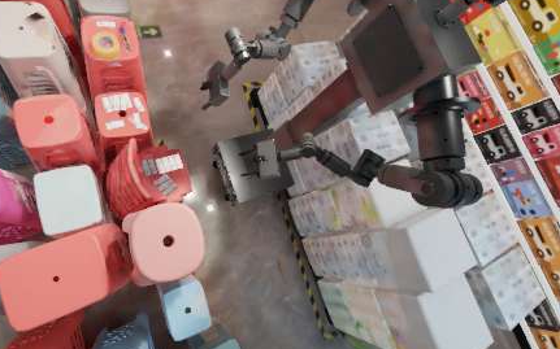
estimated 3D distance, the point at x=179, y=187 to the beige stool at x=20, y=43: 1.02 m
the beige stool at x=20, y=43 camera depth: 1.06 m
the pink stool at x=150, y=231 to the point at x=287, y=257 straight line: 1.87 m
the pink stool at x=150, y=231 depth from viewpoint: 0.84 m
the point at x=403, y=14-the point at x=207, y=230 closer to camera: the point at x=403, y=14
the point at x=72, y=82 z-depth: 1.33 m
